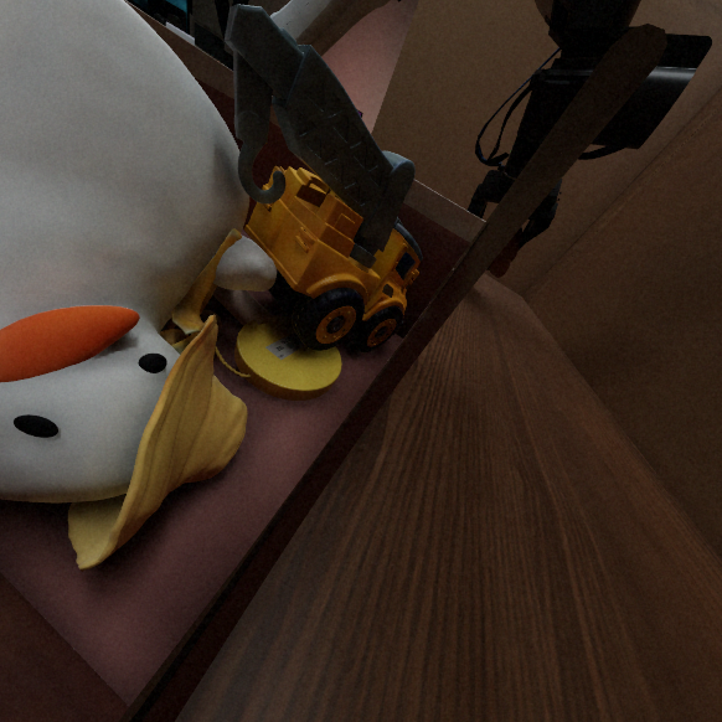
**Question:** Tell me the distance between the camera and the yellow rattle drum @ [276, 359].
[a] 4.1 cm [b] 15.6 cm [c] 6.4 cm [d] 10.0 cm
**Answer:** d

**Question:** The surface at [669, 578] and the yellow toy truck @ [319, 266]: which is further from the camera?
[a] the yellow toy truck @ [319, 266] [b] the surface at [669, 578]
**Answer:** b

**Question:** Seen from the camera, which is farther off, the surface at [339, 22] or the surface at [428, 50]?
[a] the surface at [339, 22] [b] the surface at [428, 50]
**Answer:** b

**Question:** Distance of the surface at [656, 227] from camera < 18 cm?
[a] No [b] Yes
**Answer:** a

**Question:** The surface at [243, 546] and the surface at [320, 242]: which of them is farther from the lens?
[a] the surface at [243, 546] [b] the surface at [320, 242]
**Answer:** b

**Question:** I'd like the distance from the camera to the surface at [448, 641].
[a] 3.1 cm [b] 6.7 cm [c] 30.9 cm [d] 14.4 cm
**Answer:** b

